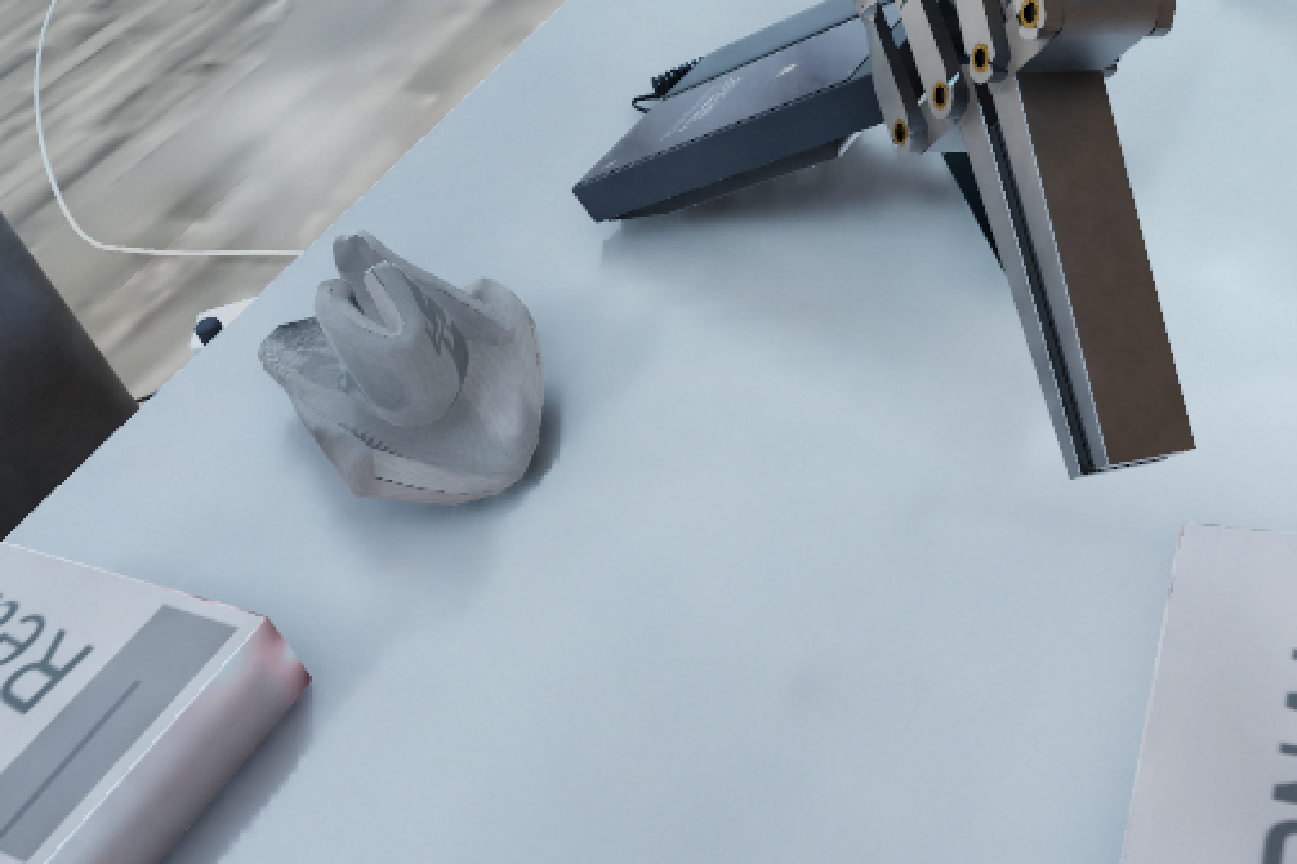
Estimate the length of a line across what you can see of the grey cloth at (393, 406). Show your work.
Physical span ~ 8.9 cm
Edges: (358, 497), (443, 279)
Apparent span = sqrt((443 - 358)**2 + (497 - 279)**2) = 234 px
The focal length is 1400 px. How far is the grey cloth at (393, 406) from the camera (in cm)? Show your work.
Distance from the camera = focal length * physical span / apparent span = 1400 * 8.9 / 234 = 53.2 cm
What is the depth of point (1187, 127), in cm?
61.3
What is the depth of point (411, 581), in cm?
49.8
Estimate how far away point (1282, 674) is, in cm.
36.1
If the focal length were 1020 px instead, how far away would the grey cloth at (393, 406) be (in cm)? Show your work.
Distance from the camera = focal length * physical span / apparent span = 1020 * 8.9 / 234 = 38.8 cm
